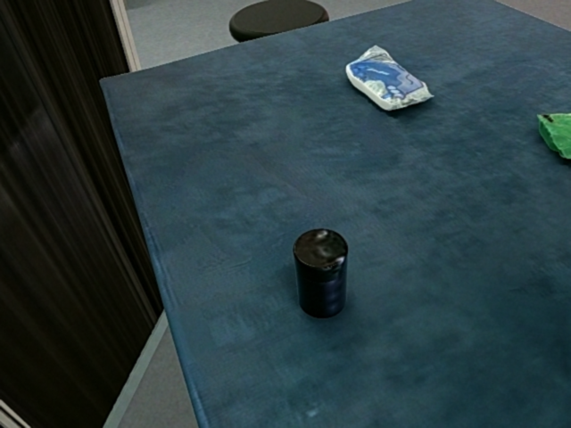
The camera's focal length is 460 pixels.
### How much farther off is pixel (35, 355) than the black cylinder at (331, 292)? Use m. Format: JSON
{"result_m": 0.436}

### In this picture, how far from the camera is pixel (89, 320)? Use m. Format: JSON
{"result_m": 0.866}

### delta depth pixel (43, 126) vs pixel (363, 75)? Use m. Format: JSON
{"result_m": 0.167}

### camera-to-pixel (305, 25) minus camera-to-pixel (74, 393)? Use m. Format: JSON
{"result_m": 0.556}

